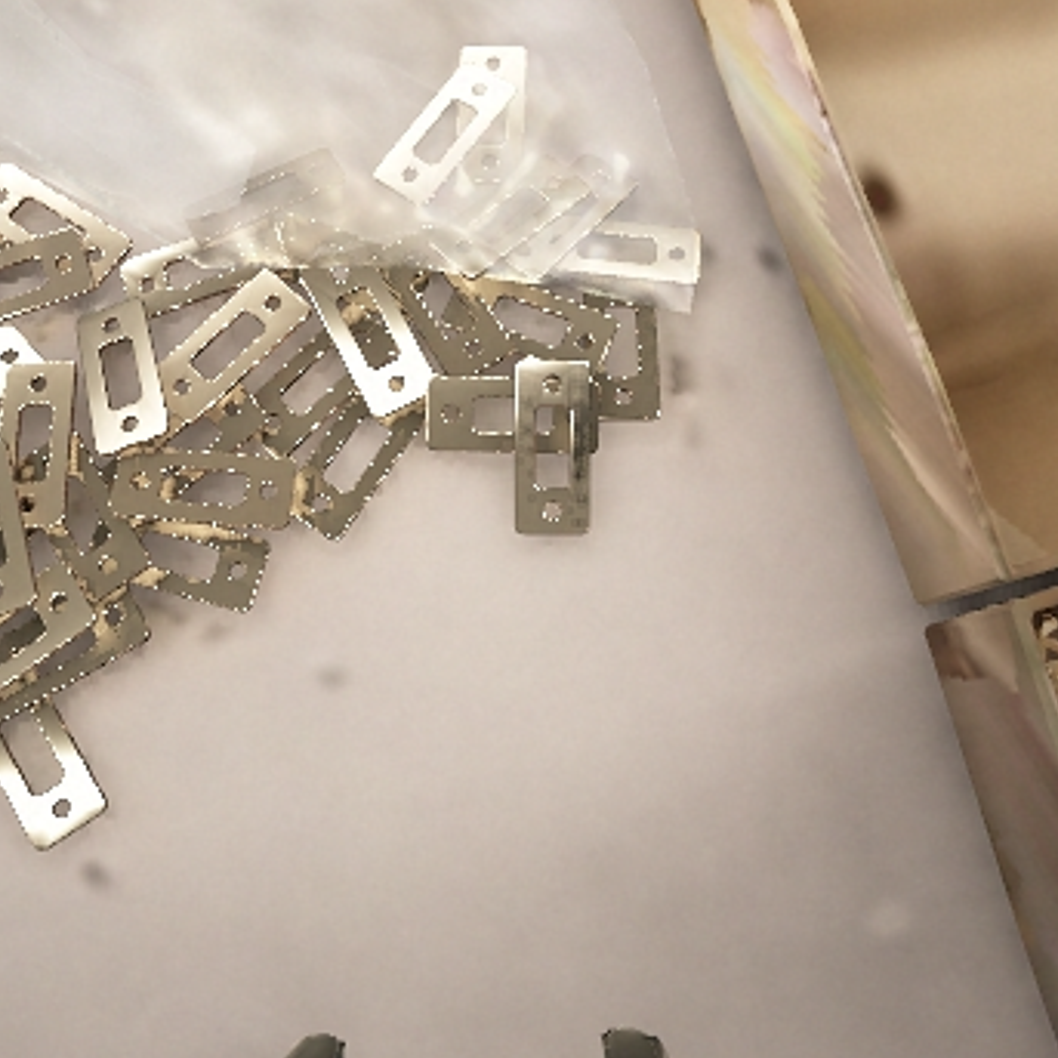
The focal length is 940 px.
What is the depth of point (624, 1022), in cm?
18.0
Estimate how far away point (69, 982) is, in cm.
18.2
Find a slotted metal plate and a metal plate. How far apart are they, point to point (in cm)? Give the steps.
Slotted metal plate: pixel (103, 433), depth ≈ 19.8 cm
Metal plate: pixel (569, 393), depth ≈ 20.0 cm
Gap across the image ≈ 9.9 cm
Depth gap = 20.0 - 19.8 = 0.2 cm
Total distance = √(gap across the image² + depth gap²) = √(9.9² + 0.2²) = 9.9 cm
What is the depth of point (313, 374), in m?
0.212
